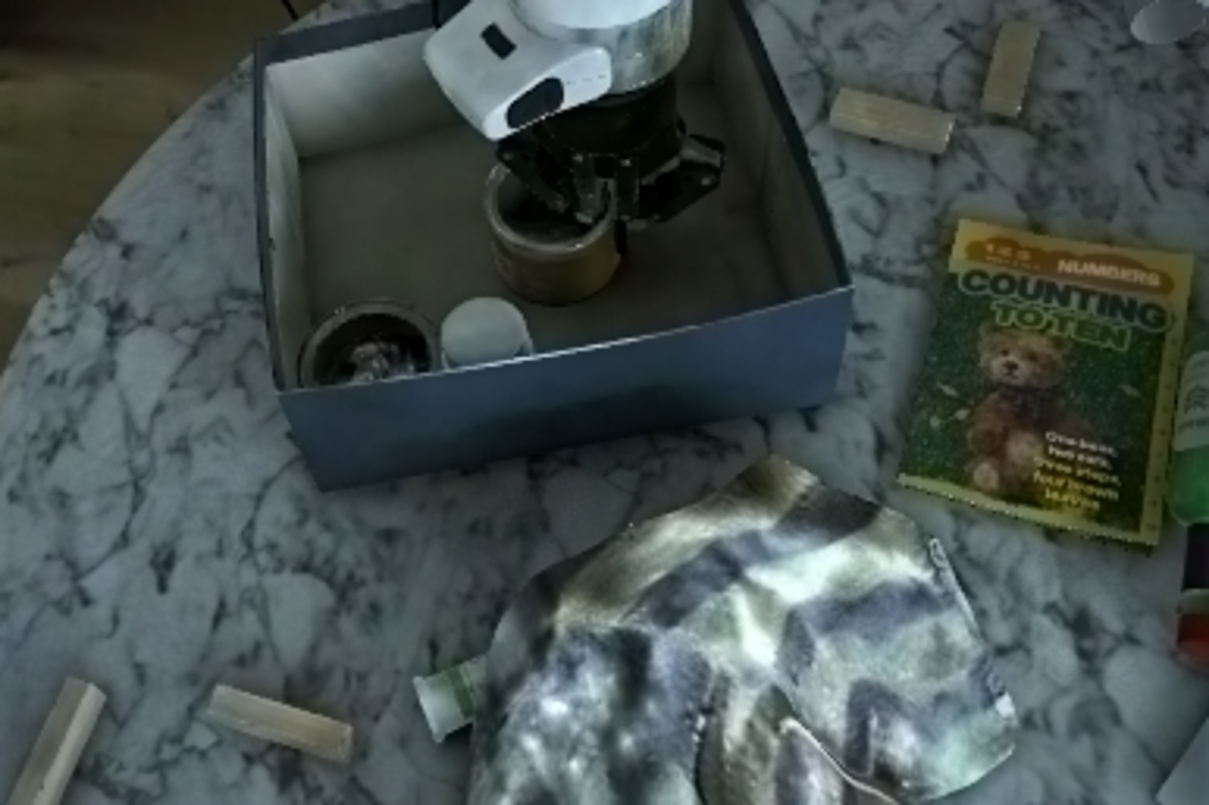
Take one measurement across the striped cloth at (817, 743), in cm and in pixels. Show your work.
True span ≈ 26.7 cm
Edge pixels: (469, 743), (1014, 743)
Apparent span = 1014 − 469 = 545 px
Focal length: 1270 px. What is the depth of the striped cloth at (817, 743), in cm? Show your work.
Depth = focal length × true span ÷ apparent span = 1270 × 26.7 ÷ 545 = 62.2 cm
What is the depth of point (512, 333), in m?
0.684
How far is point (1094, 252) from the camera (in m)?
0.766
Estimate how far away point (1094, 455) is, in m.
0.695
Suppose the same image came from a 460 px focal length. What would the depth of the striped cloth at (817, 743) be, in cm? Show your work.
Depth = focal length × true span ÷ apparent span = 460 × 26.7 ÷ 545 = 22.5 cm
